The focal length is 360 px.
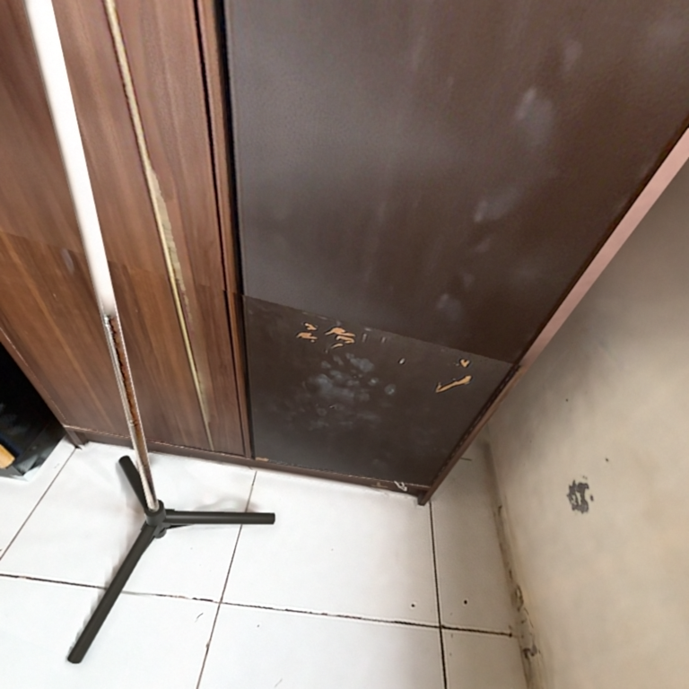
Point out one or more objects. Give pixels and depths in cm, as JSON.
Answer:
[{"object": "black tripod stand", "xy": [161, 520], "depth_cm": 63.7}]

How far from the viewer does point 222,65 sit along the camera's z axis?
29.9cm

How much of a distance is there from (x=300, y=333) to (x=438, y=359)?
0.192m

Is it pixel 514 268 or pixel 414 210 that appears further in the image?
pixel 514 268

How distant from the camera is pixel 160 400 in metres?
0.640

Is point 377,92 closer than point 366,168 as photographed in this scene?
Yes

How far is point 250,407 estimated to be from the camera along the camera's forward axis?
2.050 feet

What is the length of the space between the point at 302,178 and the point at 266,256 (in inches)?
3.96

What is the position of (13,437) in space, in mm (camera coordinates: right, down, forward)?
(-629, 176, 684)

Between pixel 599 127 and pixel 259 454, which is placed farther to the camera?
pixel 259 454

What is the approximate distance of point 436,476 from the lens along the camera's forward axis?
72.3 centimetres

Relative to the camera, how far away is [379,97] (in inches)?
11.64

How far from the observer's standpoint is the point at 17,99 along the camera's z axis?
32.6cm

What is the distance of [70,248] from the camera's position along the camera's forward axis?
434mm

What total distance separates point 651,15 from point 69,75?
450mm

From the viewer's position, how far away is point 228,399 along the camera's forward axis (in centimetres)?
61.5

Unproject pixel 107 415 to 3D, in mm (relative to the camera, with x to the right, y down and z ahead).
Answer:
(-458, 138, 696)

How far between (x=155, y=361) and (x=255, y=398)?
165mm
